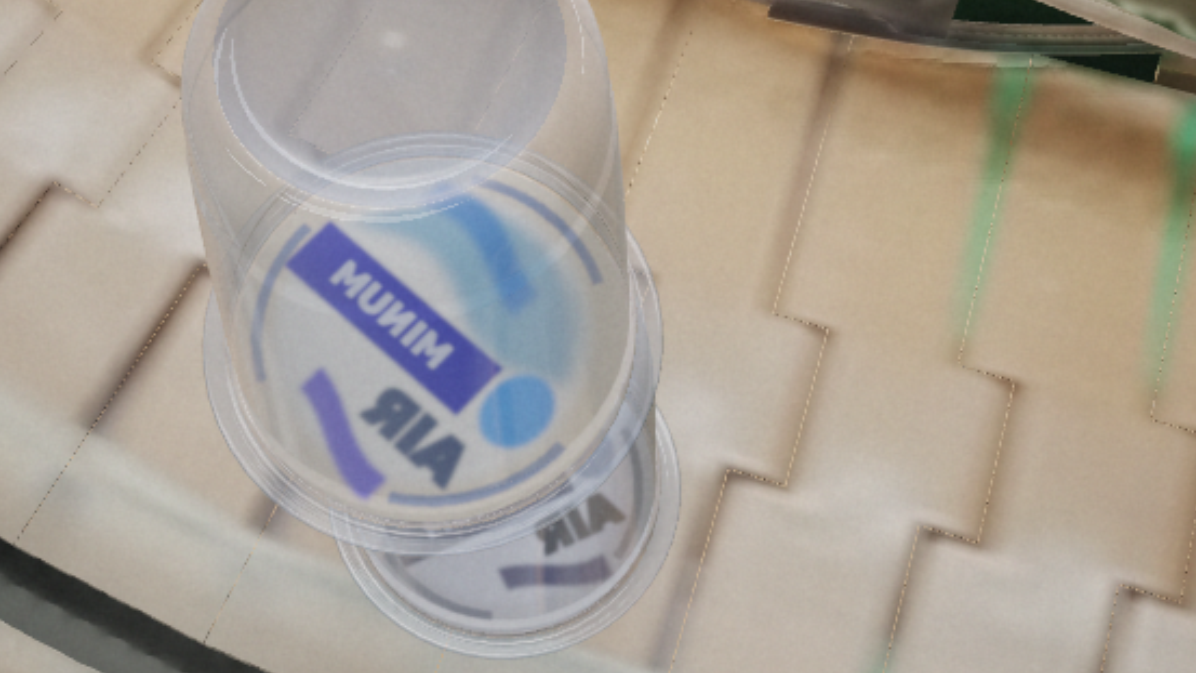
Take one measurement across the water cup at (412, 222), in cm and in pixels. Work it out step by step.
Actual size ≈ 4.8 cm
Opposite edges: (203, 241), (624, 203)
Apparent size = √((624 − 203)² + (241 − 203)²) = 423 px
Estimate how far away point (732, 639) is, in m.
0.295
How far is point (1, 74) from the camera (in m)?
0.343
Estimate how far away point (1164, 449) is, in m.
0.305
